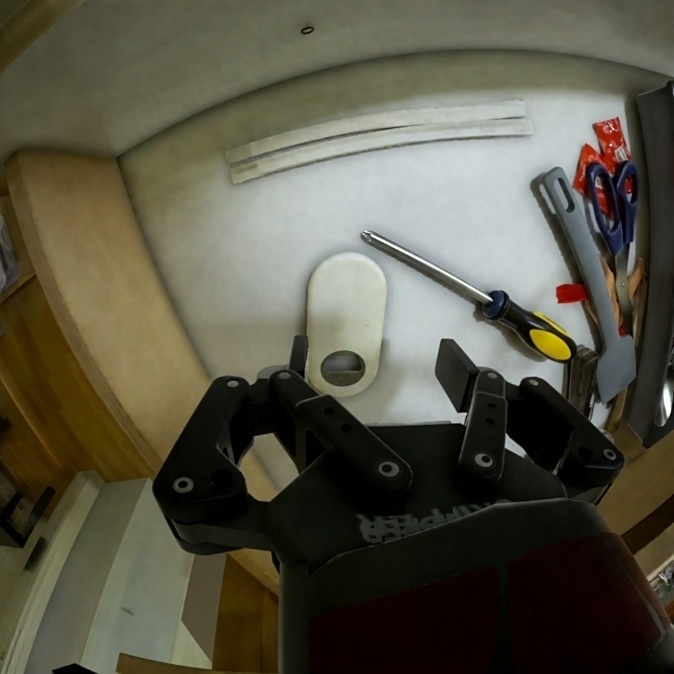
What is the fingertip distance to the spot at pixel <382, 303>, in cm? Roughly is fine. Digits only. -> 5
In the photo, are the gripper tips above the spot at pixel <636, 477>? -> Yes
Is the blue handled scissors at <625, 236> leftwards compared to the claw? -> No
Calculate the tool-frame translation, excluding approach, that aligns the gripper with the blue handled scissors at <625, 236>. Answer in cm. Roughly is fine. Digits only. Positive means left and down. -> (-23, -7)
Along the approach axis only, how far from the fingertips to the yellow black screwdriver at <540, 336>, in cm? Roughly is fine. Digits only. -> 3
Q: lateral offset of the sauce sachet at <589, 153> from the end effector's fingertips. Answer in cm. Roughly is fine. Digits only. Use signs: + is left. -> -18
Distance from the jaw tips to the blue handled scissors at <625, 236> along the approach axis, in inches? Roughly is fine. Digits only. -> 2
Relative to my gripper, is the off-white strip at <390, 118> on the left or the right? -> right
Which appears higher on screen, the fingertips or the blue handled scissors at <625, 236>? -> The blue handled scissors at <625, 236>
